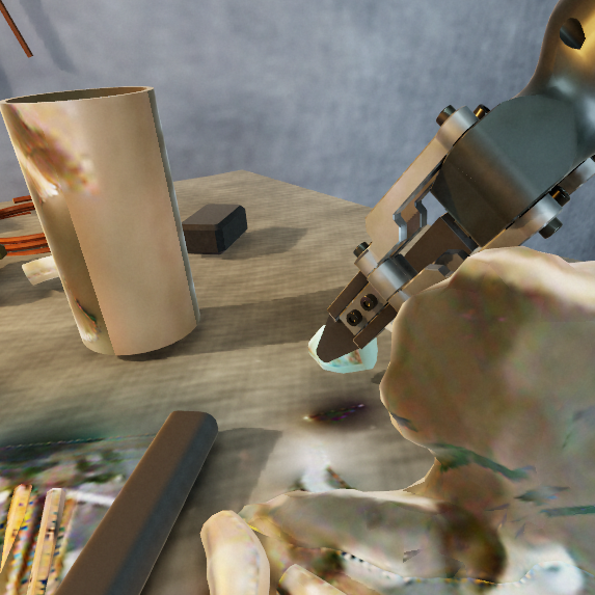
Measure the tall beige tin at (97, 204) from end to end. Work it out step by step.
True span ≈ 14.8 cm
Edges: (74, 90), (129, 355)
Apparent span = √((129 − 74)² + (355 − 90)²) = 271 px
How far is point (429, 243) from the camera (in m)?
0.222
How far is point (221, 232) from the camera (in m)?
0.445
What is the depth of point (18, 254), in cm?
46.2
